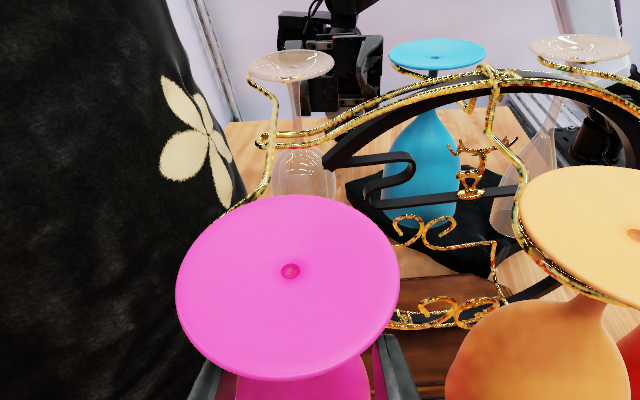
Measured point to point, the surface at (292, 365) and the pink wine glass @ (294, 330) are 1.1cm apart.
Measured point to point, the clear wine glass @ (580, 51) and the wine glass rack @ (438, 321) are 25.3cm apart.
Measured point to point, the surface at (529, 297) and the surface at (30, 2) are 42.6cm apart.
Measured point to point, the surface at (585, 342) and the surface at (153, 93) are 26.2cm apart.
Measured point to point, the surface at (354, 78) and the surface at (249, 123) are 49.6cm apart.
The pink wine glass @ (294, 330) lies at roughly 9.5cm from the camera.
